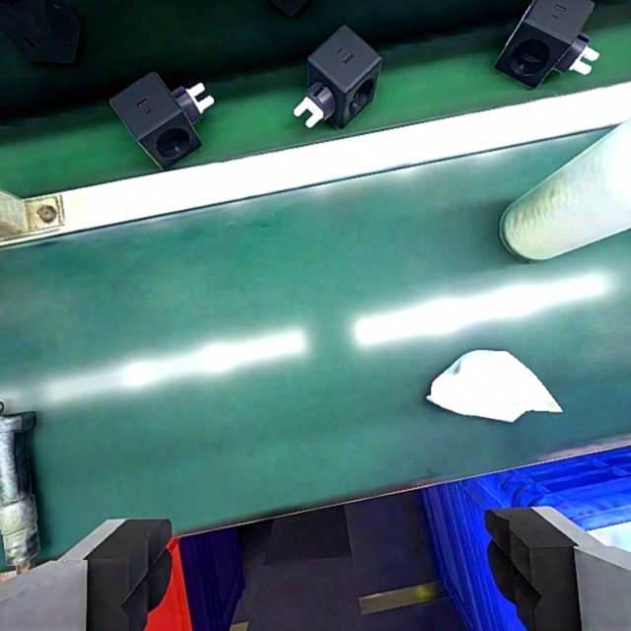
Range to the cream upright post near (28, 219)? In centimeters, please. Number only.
35.8
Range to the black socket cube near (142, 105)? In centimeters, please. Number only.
31.6
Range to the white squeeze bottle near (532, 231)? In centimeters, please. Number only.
30.9
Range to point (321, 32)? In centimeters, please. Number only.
38.6
